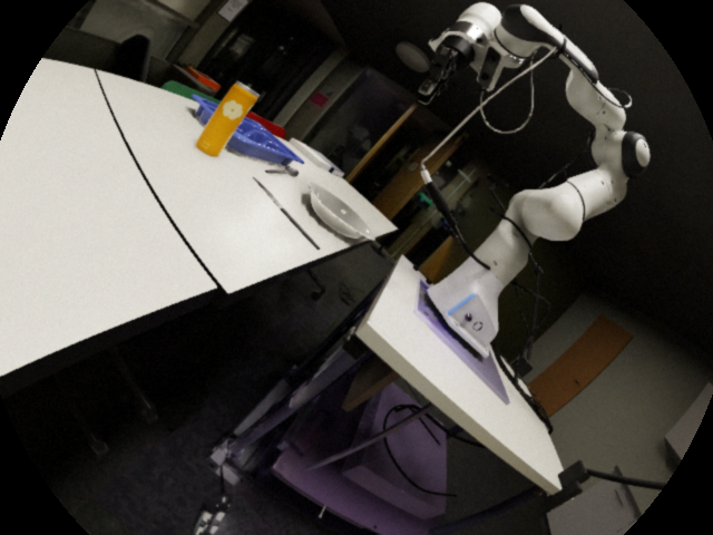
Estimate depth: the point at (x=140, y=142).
265 millimetres.
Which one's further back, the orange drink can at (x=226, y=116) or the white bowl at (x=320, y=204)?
The white bowl.
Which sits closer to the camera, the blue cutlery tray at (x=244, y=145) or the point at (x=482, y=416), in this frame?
The point at (x=482, y=416).
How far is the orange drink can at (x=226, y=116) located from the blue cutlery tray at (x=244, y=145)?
169 millimetres.
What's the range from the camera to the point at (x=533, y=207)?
450 millimetres.
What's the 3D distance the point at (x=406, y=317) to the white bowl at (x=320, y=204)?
297 millimetres.
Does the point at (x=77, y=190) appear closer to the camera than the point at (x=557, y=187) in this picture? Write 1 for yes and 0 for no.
1
